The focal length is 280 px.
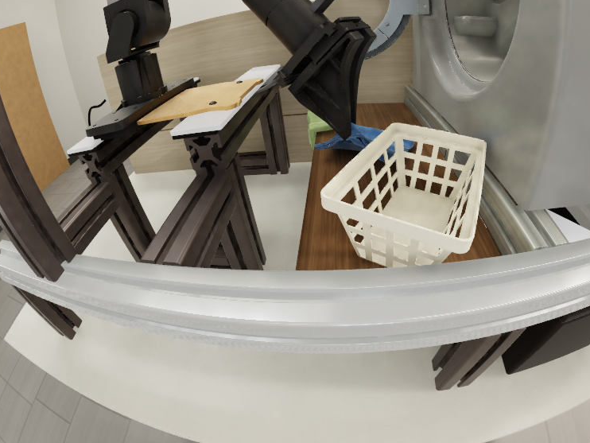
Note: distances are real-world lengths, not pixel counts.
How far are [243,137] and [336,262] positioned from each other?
7.43 inches

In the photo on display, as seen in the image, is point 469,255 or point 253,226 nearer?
point 469,255

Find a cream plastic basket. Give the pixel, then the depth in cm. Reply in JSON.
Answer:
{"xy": [391, 242], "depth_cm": 17.9}

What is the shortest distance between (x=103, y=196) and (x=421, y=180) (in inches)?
14.96

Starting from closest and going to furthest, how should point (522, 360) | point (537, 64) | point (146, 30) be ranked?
point (537, 64) < point (522, 360) < point (146, 30)

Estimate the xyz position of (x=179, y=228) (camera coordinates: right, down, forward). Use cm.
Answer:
(-10.1, 0.8, 23.5)

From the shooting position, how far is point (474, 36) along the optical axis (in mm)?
297

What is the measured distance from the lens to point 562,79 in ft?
0.341

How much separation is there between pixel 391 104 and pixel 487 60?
222 millimetres

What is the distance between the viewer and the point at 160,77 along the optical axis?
0.320m

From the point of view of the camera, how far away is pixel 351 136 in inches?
11.96

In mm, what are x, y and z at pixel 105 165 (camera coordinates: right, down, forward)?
(-241, -63, 301)

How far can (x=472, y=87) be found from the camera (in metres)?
0.271

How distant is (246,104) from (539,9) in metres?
0.320

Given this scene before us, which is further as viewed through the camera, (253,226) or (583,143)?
(253,226)

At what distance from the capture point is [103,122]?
10.51 inches

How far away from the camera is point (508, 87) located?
16.5 cm

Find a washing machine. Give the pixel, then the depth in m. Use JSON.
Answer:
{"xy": [561, 134], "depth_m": 0.127}

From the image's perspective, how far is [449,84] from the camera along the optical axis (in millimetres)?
299
